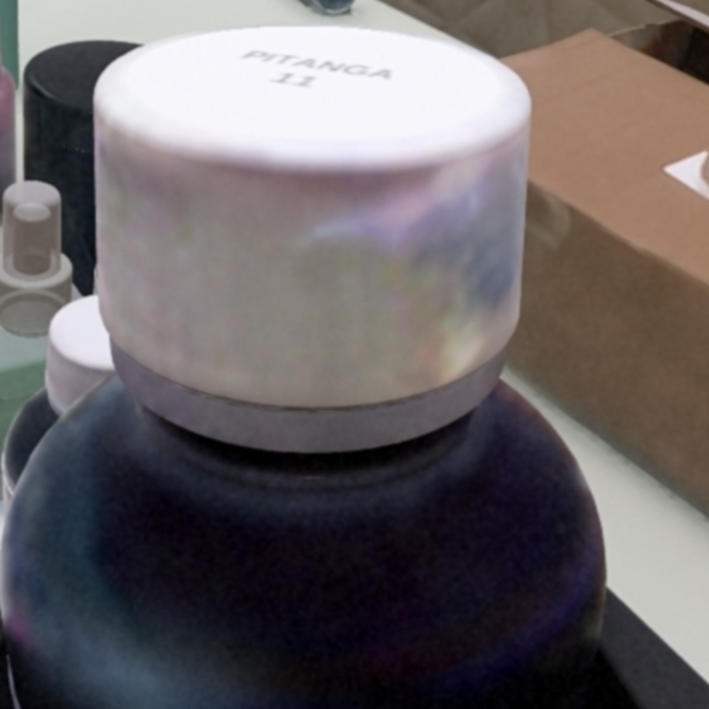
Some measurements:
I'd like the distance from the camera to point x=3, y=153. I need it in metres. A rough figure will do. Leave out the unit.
0.42
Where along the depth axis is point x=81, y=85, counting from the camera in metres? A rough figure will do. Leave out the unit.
0.34
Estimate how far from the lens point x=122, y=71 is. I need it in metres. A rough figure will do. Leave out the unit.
0.07
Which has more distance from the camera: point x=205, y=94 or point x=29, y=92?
point x=29, y=92
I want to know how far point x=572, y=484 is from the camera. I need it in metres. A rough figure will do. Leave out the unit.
0.08
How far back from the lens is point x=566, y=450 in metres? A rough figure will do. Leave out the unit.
0.09
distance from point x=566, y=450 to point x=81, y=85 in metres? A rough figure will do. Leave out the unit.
0.29
